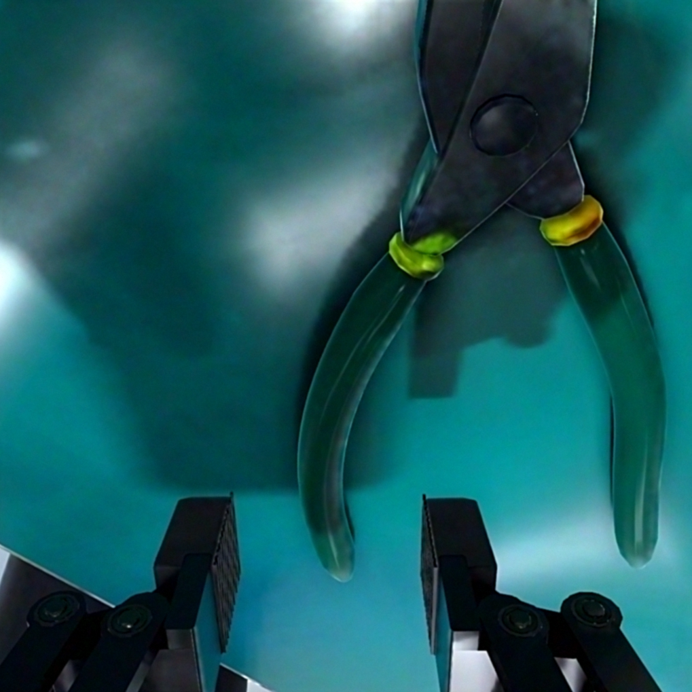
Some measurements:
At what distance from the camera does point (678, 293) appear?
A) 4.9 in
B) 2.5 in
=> A
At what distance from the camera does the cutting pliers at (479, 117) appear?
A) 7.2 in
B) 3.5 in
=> B
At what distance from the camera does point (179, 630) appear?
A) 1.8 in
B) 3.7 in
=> B
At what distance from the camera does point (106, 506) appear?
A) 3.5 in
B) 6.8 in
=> B
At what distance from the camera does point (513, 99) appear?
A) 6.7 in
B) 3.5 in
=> B
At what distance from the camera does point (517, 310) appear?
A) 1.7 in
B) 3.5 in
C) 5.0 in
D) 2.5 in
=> C
